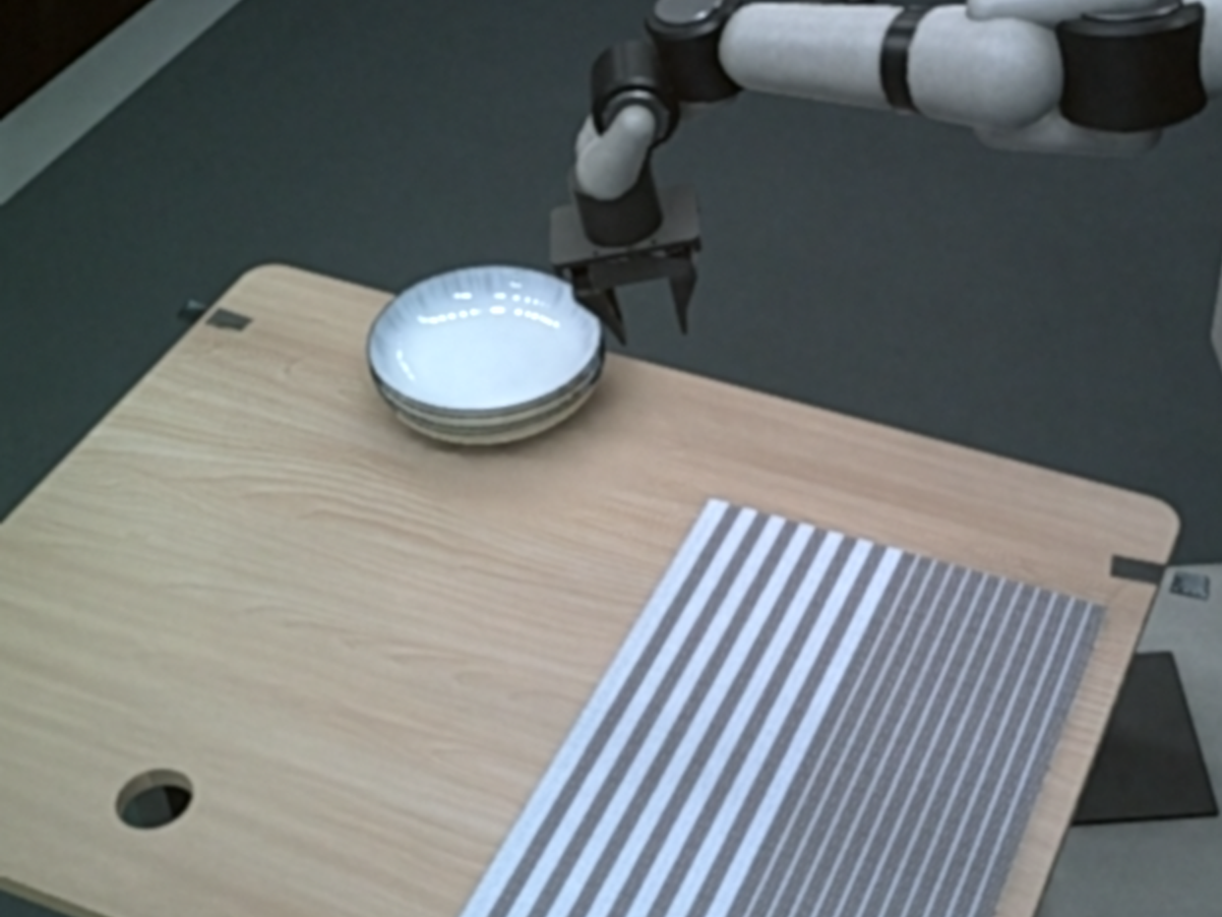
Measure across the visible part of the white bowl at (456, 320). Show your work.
Real span ≈ 17.9 cm
Opposite edges: (368, 341), (599, 341)
Apparent span = 599 - 368 = 231 px
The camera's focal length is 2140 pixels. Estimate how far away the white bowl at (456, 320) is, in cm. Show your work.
Distance from the camera = focal length * real span / apparent span = 2140 * 17.9 / 231 = 165.8 cm
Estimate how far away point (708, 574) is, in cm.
152.3
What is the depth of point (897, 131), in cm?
314.1
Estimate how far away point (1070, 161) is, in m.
3.080
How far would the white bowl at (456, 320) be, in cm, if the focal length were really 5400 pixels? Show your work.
Distance from the camera = focal length * real span / apparent span = 5400 * 17.9 / 231 = 418.4 cm
